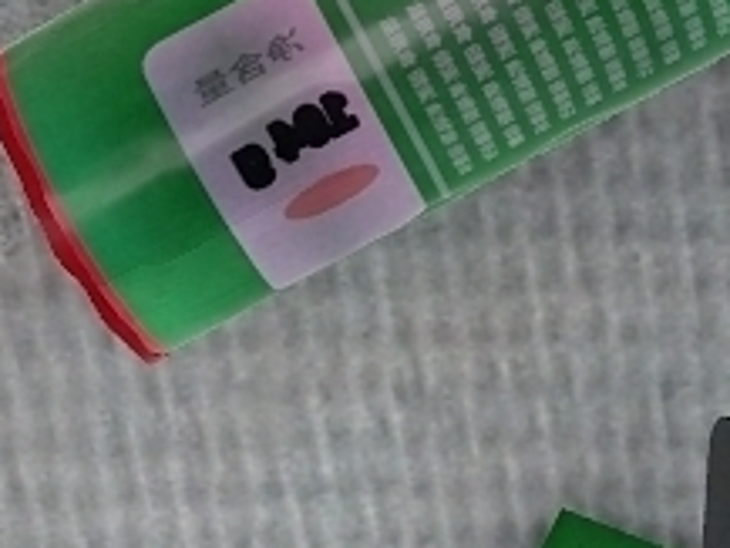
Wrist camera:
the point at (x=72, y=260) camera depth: 301 millimetres
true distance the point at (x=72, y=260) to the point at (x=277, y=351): 85 millimetres
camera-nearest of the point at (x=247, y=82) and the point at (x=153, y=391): the point at (x=247, y=82)
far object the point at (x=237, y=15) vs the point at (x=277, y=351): the point at (x=277, y=351)
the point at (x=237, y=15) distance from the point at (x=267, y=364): 101 millimetres
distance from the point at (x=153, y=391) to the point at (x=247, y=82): 102 millimetres
